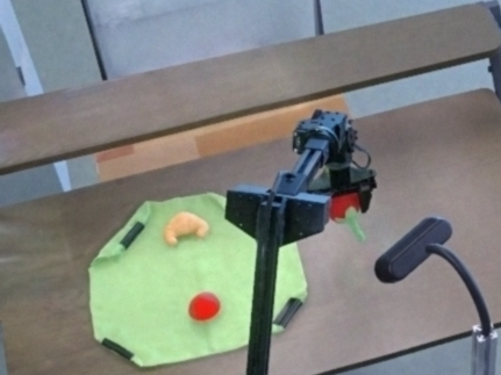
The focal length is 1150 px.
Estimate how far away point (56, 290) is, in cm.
162.0
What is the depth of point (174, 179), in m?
1.747
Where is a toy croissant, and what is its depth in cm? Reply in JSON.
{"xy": [173, 230], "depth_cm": 165.7}
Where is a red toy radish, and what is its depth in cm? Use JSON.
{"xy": [346, 207], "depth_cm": 158.7}
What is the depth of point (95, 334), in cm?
156.6
